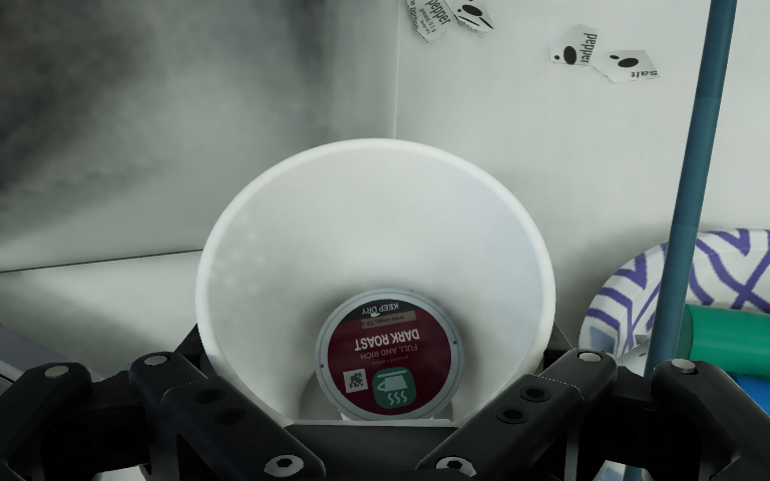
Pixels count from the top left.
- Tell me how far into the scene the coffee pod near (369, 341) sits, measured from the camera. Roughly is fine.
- roughly 22 centimeters
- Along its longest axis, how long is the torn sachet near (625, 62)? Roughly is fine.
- roughly 3 centimeters
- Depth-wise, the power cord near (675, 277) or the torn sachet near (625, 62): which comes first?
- the power cord
